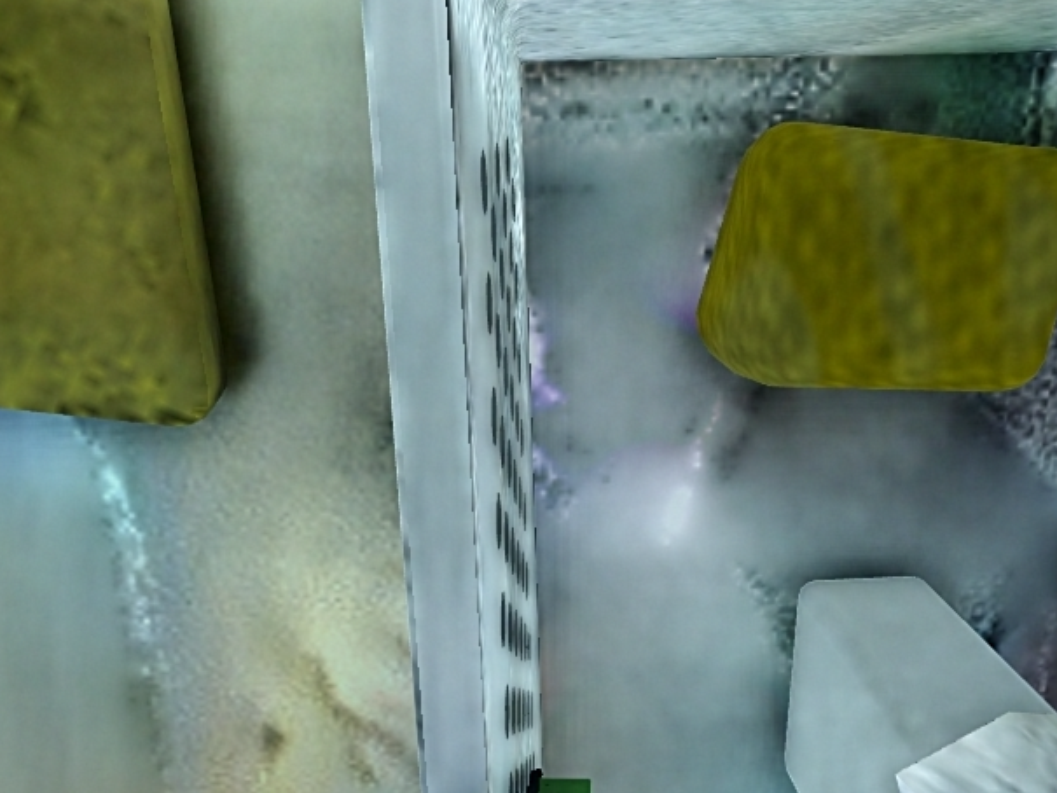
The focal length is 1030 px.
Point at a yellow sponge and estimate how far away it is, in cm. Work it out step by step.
Location: (818, 269)
Endpoints: (880, 389), (906, 132)
Apparent span = √((906 − 880)² + (389 − 132)²) = 258 px
Physical span ≈ 4.6 cm
Distance = focal length × physical span / apparent span = 1030 × 4.6 / 258 = 18.4 cm
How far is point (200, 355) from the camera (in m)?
0.18
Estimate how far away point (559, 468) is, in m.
0.22
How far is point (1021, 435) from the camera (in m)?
0.23
